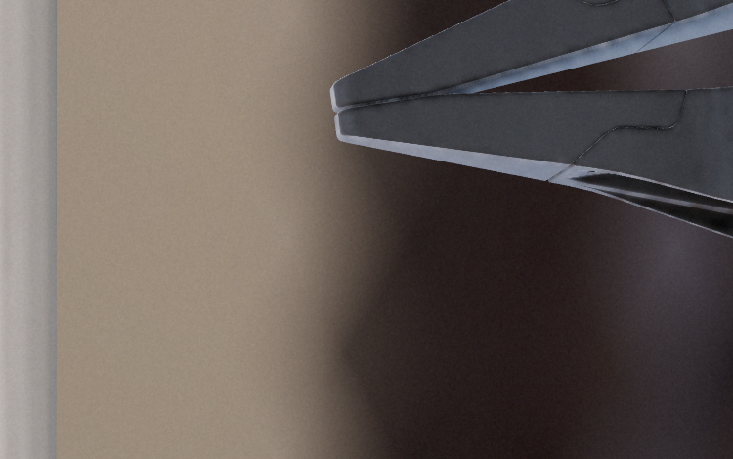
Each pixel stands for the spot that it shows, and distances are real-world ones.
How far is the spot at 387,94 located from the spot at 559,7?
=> 1.1 inches
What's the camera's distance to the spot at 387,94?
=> 19.8 inches
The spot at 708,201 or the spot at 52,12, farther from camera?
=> The spot at 708,201
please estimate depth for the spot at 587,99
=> 19.7 inches
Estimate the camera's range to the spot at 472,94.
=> 19.8 inches
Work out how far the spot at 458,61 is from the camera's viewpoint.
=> 19.8 inches
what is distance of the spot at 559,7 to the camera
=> 19.7 inches
